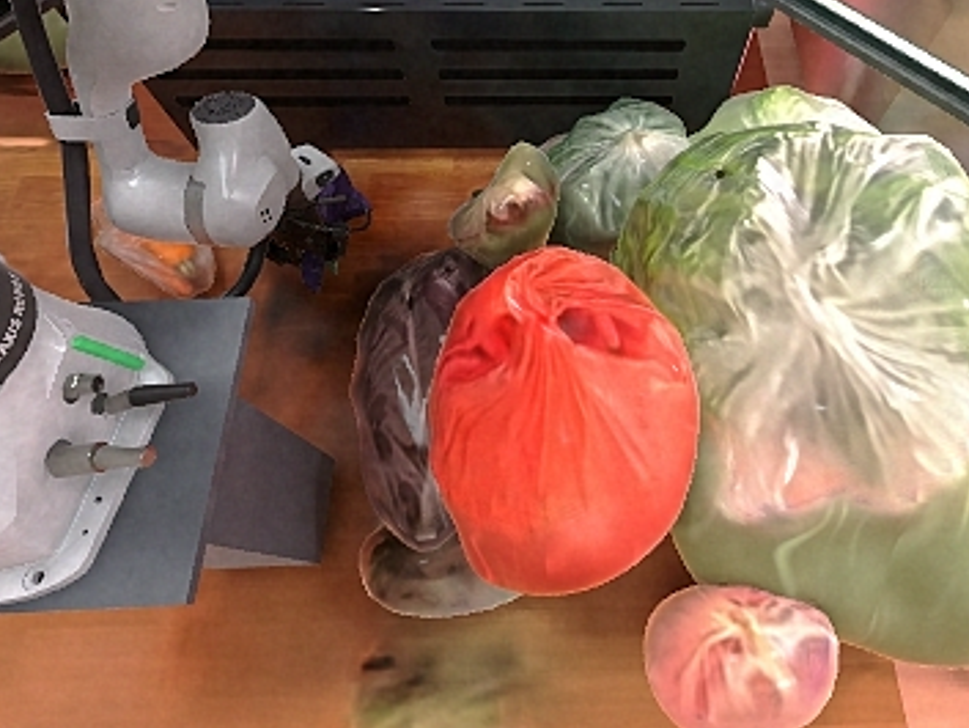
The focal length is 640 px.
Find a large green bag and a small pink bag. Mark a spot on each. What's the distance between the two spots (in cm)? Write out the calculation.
Large green bag: pixel (863, 479), depth ~ 57.3 cm
Small pink bag: pixel (706, 638), depth ~ 61.0 cm
Difference in the image plane ~ 21.1 cm
Depth difference = 61.0 - 57.3 = 3.7 cm
Straight-line distance = sqrt(difference in the image plane**2 + depth difference**2) = sqrt(21.1**2 + 3.7**2) = 21.4 cm
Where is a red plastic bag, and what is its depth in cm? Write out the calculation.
Pixel: (536, 377)
Opposite edges: (564, 247), (564, 593)
Size in pixels = 593 - 247 = 346 px
Actual size ~ 33.0 cm
Distance = focal length * actual size / size in pixels = 640 * 33.0 / 346 = 61.0 cm
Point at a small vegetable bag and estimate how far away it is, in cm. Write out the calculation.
Pixel: (506, 207)
Opposite edges: (474, 257), (554, 168)
Size in pixels = sqrt((554 - 474)**2 + (257 - 168)**2) = 120 px
Actual size ~ 15.6 cm
Distance = focal length * actual size / size in pixels = 640 * 15.6 / 120 = 83.2 cm
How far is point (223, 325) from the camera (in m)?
0.537
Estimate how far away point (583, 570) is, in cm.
57.7
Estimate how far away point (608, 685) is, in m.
0.797
